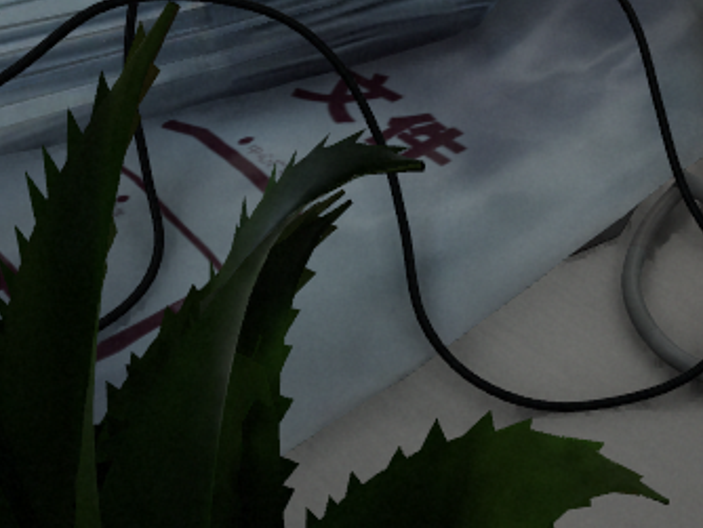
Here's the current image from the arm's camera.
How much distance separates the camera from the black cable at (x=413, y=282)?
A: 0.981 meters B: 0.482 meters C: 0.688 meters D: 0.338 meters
D

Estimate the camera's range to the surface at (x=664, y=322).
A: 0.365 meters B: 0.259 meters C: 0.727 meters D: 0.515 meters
A

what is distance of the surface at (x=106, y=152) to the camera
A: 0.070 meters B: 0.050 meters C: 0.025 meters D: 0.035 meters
D

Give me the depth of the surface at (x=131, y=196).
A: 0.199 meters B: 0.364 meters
B

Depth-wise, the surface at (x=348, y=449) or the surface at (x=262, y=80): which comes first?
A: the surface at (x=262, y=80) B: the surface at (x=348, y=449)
B

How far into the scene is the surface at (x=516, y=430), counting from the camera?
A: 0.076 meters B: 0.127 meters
A

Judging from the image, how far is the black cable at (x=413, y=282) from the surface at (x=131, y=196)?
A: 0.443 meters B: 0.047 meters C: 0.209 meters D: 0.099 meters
D

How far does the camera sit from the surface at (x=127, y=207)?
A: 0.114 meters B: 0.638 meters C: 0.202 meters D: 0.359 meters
D

